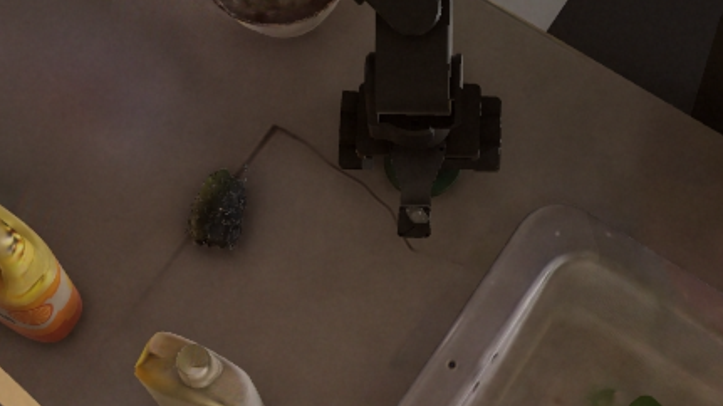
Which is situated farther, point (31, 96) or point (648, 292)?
point (31, 96)

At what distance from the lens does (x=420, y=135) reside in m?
1.293

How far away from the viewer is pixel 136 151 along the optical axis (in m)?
1.473

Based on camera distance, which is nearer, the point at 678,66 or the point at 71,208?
the point at 71,208

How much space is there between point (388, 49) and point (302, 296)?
0.887ft

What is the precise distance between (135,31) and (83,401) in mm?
353

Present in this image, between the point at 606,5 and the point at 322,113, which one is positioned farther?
the point at 606,5

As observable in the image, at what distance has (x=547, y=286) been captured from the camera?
1378 millimetres

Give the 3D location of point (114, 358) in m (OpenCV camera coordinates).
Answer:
(-0.212, 0.134, 1.405)

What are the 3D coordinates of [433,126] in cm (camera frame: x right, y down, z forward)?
(5.7, -6.1, 129.2)

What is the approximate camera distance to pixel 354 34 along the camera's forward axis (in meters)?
1.501

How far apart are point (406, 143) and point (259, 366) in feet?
0.786

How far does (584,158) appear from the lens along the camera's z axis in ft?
4.729

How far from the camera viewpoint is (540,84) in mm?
1470

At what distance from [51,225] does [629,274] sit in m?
0.511

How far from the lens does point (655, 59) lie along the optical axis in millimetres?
2109

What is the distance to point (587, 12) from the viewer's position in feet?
7.019
